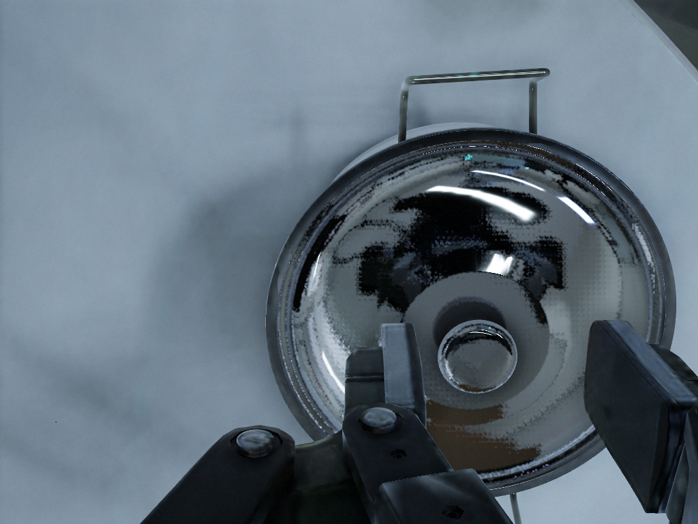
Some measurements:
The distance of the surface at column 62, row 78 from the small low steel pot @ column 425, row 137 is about 10.2 cm.
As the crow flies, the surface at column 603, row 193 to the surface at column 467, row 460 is 7.4 cm.
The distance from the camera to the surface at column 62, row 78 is 21.4 cm.
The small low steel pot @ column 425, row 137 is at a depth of 17.9 cm.
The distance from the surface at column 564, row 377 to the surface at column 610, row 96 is 7.8 cm.
